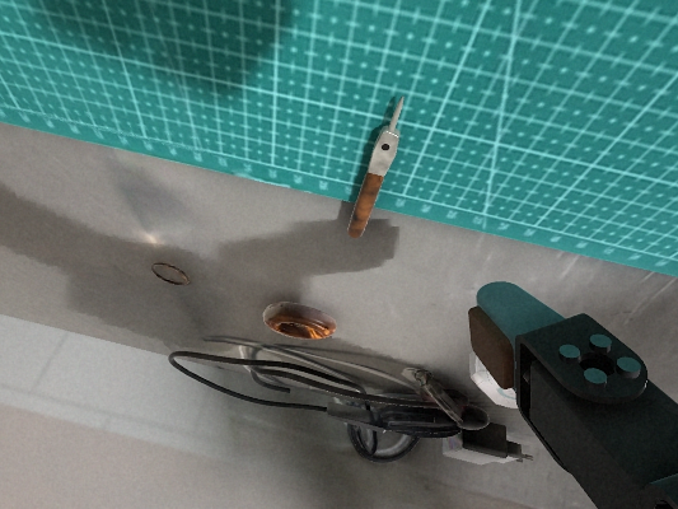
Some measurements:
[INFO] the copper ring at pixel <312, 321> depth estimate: 230 millimetres
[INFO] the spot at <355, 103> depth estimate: 118 millimetres
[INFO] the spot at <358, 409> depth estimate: 346 millimetres
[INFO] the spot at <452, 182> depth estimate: 137 millimetres
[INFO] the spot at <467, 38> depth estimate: 99 millimetres
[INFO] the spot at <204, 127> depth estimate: 135 millimetres
